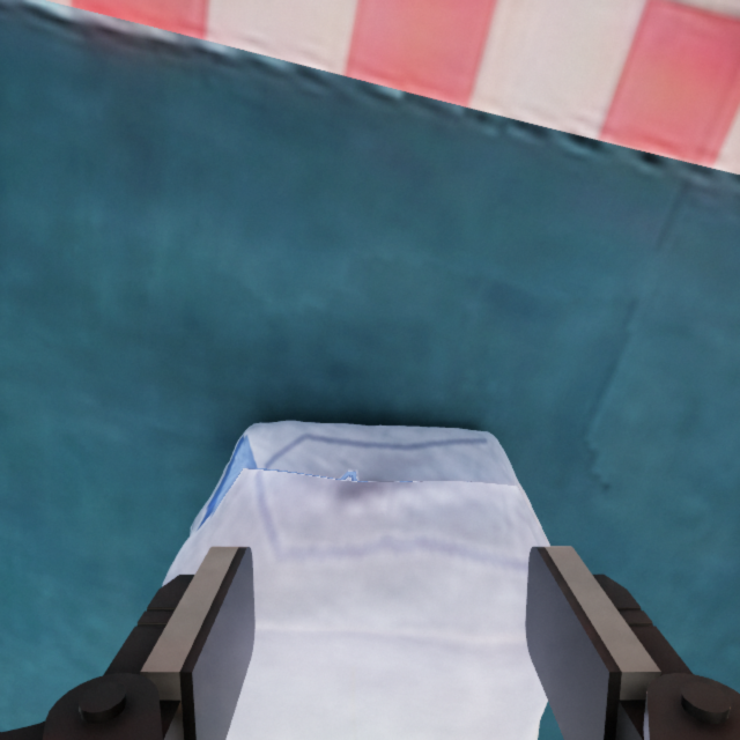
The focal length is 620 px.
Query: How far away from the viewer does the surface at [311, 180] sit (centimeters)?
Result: Measured from the camera, the surface at [311, 180] is 20.0 cm away.
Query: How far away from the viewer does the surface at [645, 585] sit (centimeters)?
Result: Measured from the camera, the surface at [645, 585] is 27.4 cm away.
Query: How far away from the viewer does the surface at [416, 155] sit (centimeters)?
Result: Measured from the camera, the surface at [416, 155] is 19.6 cm away.
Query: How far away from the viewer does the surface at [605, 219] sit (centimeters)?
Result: Measured from the camera, the surface at [605, 219] is 20.4 cm away.
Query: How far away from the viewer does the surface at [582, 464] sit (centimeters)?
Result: Measured from the camera, the surface at [582, 464] is 24.6 cm away.
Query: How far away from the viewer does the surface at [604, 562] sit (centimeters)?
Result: Measured from the camera, the surface at [604, 562] is 26.8 cm away.
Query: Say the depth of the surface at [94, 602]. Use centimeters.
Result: The estimated depth of the surface at [94, 602] from the camera is 28.2 cm.
